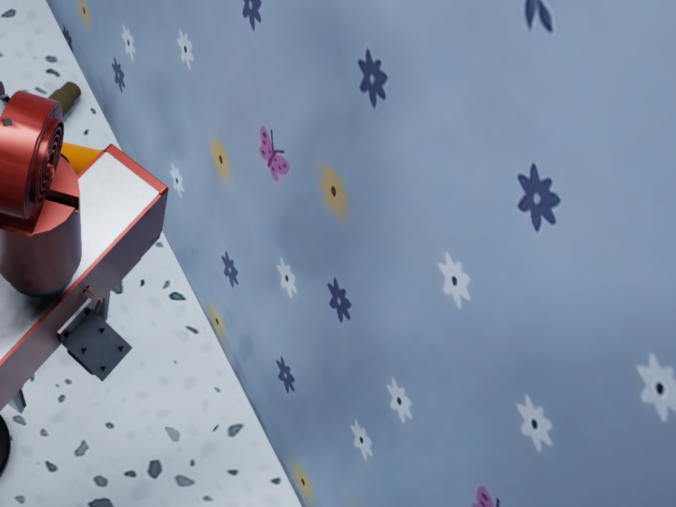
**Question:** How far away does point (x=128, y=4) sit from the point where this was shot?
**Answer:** Around 1.089m.

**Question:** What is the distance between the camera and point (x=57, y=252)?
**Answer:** Around 0.475m.

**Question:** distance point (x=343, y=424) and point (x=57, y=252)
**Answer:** Around 0.508m.

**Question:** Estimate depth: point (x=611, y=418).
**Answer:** Around 0.597m.

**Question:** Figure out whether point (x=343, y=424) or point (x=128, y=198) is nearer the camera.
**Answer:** Point (x=128, y=198).

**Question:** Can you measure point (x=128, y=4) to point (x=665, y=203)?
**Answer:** Around 0.741m.

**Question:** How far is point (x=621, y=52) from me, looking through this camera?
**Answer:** Around 0.505m.

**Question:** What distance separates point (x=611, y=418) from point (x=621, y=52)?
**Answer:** Around 0.221m.

